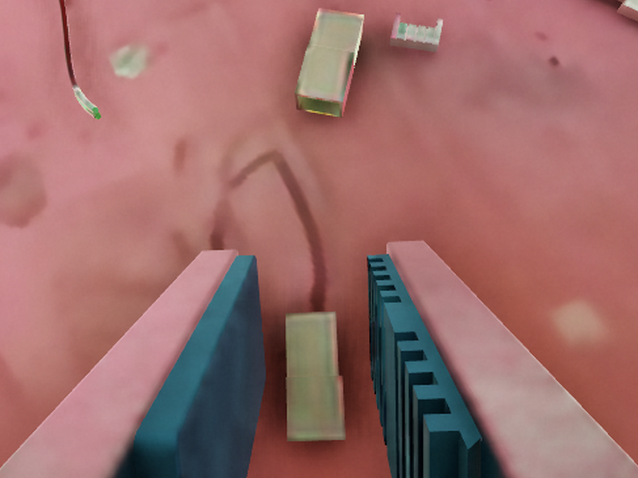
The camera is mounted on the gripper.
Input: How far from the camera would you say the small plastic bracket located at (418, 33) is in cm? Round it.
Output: 12 centimetres
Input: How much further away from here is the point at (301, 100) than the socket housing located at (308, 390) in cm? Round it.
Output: 2 centimetres
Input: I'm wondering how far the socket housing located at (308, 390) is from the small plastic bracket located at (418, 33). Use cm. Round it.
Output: 9 centimetres
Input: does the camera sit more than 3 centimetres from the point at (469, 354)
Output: Yep
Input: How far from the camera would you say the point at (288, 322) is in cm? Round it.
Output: 10 centimetres
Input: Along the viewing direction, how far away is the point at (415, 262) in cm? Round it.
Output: 7 centimetres
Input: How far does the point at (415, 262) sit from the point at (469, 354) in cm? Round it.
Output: 3 centimetres
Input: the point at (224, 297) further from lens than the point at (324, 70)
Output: Nope
